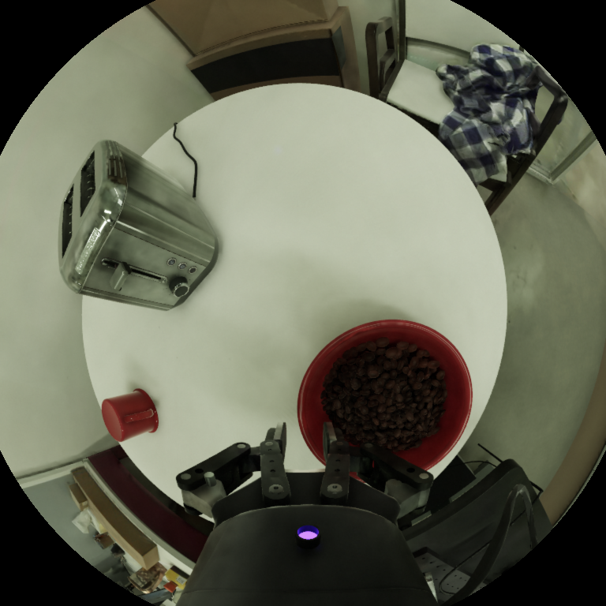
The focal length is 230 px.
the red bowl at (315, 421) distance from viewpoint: 21.0cm
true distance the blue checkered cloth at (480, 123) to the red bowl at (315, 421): 74.0cm
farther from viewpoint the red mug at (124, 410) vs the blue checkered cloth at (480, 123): The blue checkered cloth
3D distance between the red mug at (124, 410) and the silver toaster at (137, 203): 32.2cm
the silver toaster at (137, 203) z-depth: 17.1cm
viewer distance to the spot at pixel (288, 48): 39.9cm
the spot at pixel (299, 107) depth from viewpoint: 30.6cm
